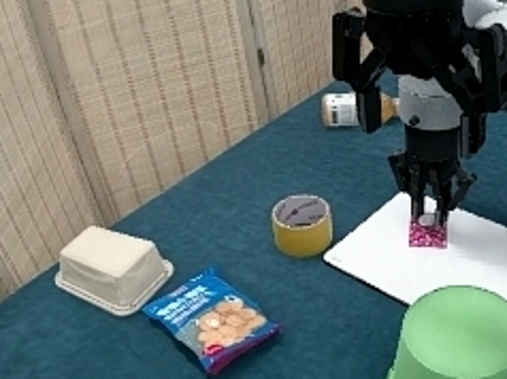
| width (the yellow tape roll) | 8.0 cm |
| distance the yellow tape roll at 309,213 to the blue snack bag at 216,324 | 25.8 cm |
